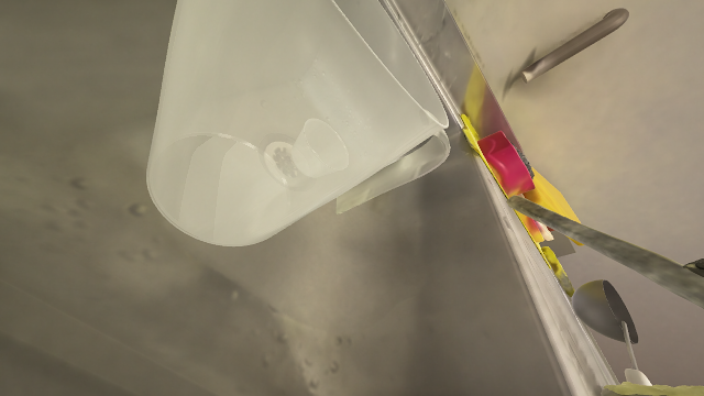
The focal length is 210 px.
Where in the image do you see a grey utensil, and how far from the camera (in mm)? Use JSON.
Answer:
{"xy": [601, 312], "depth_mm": 299}

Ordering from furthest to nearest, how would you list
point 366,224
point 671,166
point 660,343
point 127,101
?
1. point 660,343
2. point 671,166
3. point 366,224
4. point 127,101

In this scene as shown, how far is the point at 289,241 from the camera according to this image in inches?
7.94

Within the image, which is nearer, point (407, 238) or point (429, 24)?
point (407, 238)

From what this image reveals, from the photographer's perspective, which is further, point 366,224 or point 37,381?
point 366,224

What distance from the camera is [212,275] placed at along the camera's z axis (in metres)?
0.143

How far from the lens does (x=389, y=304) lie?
183mm

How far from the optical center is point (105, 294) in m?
0.092

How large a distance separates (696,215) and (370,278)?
0.662 metres

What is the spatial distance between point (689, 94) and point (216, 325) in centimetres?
65.7

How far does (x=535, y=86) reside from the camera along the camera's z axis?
1.182ft

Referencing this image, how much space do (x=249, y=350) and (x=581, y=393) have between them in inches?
6.65

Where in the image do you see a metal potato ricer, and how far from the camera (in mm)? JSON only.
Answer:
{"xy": [666, 270], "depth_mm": 142}

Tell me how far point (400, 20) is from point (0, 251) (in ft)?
1.370

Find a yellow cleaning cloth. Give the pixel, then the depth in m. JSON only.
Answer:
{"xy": [473, 144], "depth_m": 0.296}

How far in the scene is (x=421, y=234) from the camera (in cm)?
22.7

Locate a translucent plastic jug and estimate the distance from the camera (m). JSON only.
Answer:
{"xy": [272, 75], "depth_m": 0.060}

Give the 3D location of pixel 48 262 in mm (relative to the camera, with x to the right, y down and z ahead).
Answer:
(-121, 26, 84)

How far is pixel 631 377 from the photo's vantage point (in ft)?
0.653

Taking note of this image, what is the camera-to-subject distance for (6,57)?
108 mm

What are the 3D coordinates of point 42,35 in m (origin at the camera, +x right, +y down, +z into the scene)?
(-0.172, -0.090, 0.118)
